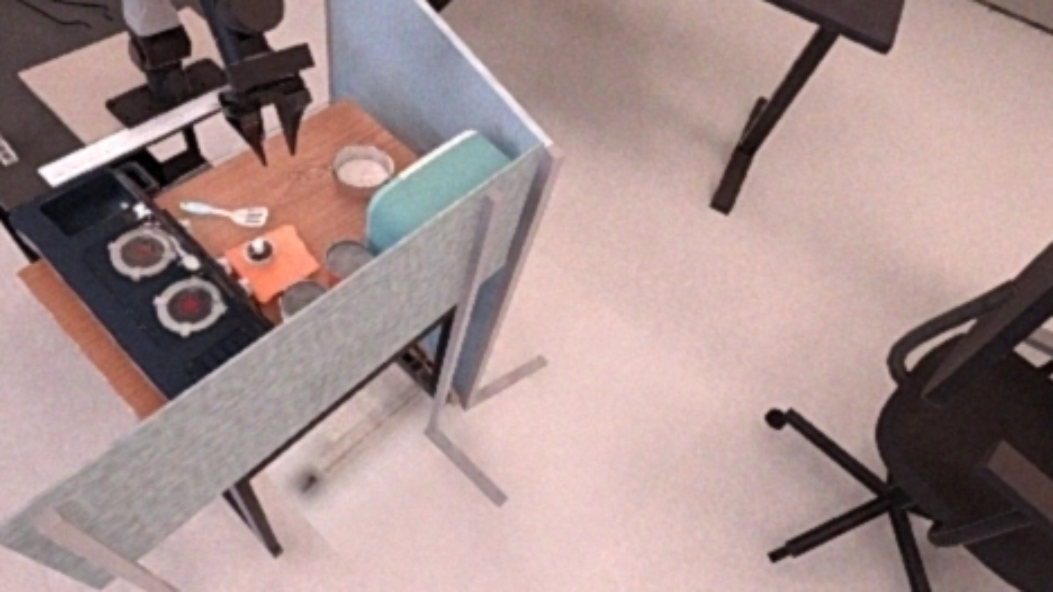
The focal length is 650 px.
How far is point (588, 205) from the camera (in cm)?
212.1
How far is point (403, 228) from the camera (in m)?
0.872
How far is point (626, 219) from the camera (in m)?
2.117
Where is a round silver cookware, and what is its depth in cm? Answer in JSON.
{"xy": [354, 178], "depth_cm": 108.3}
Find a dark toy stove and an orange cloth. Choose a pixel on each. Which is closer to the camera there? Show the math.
Dark toy stove: pixel (106, 259), depth ≈ 88.8 cm
Orange cloth: pixel (284, 241), depth ≈ 98.7 cm
Comparison: 88.8 < 98.7
Closer to the camera: dark toy stove
